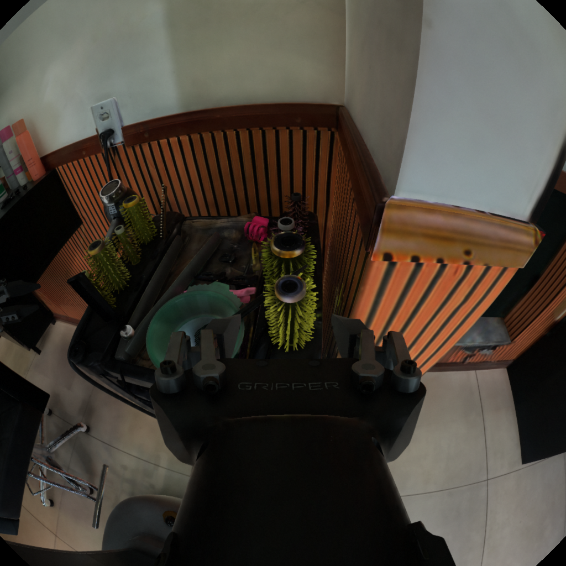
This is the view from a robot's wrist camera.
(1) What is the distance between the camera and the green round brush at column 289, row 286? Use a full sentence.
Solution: The range from the camera to the green round brush at column 289, row 286 is 25.4cm.
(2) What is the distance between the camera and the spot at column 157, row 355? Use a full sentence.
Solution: The range from the camera to the spot at column 157, row 355 is 28.9cm.
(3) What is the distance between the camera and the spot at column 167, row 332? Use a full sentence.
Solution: The range from the camera to the spot at column 167, row 332 is 33.3cm.
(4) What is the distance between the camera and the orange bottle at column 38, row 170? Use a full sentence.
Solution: The range from the camera to the orange bottle at column 38, row 170 is 46.5cm.
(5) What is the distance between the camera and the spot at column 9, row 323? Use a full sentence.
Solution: The range from the camera to the spot at column 9, row 323 is 21.4cm.
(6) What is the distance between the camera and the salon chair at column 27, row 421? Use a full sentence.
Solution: The range from the camera to the salon chair at column 27, row 421 is 50.1cm.
